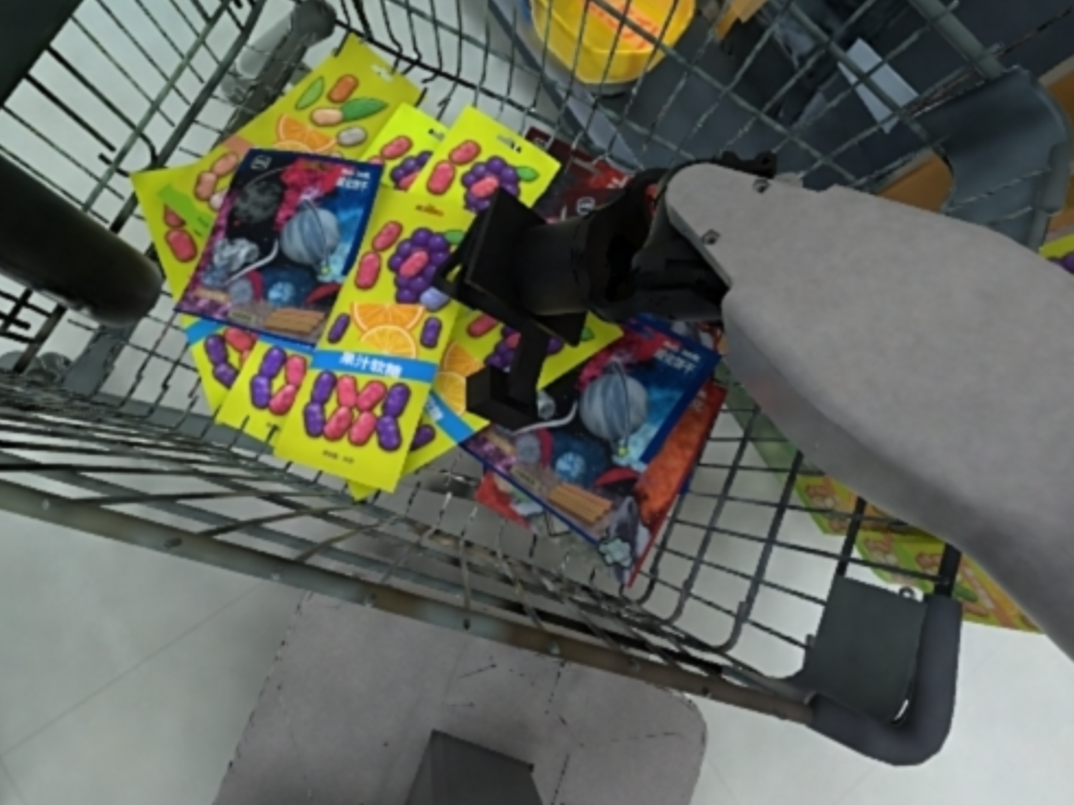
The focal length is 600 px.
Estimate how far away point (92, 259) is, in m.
0.429
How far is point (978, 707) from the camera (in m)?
1.012
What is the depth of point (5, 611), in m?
0.824
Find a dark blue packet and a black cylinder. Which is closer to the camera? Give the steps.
Dark blue packet: at (237, 281), depth ≈ 47.6 cm
Black cylinder: at (27, 226), depth ≈ 38.0 cm
Comparison: 38.0 < 47.6
Closer to the camera: black cylinder
